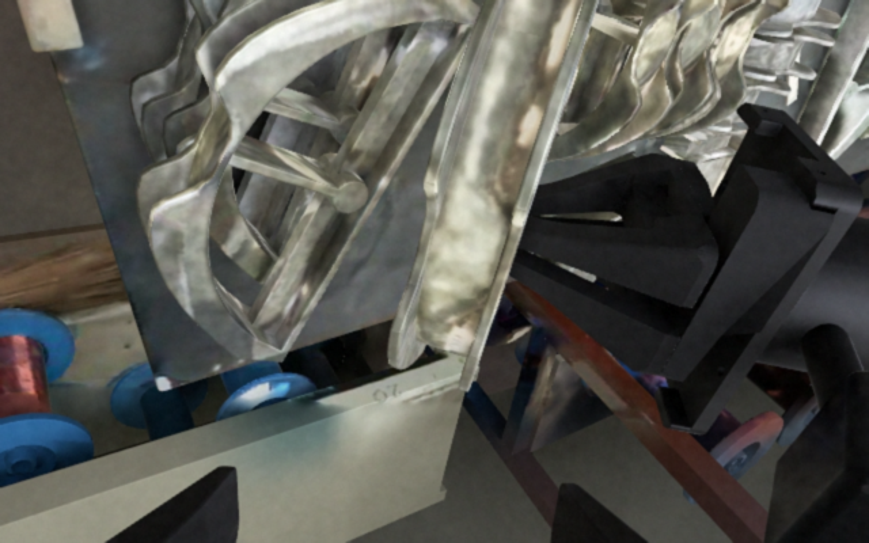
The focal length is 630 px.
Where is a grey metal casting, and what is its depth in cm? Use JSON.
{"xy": [490, 111], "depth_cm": 18.6}
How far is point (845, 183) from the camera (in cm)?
17.0
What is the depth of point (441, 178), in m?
0.180
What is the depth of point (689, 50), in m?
0.362
